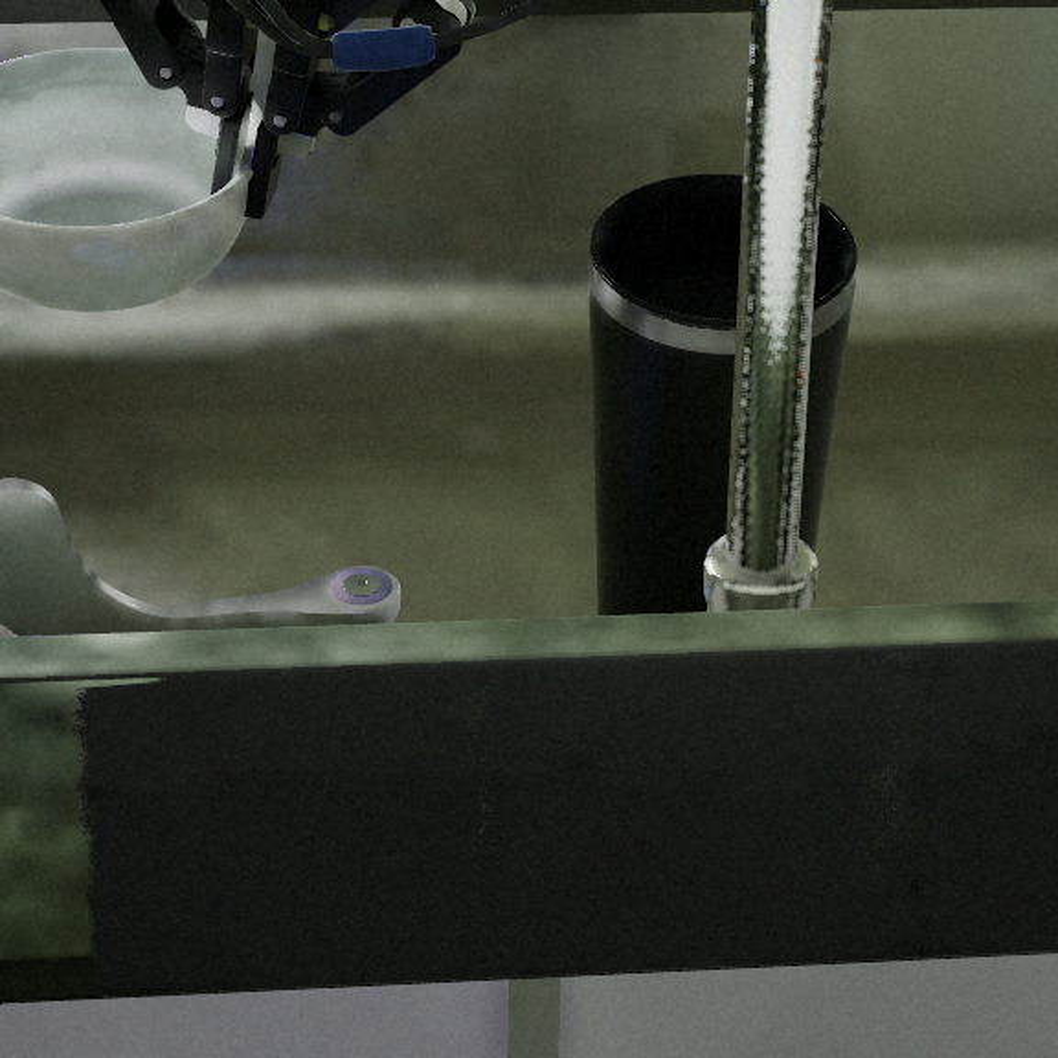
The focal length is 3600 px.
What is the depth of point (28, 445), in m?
1.315
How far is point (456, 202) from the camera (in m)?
1.364
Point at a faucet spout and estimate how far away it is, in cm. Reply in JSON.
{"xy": [803, 67], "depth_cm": 82.2}
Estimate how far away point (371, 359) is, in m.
1.369
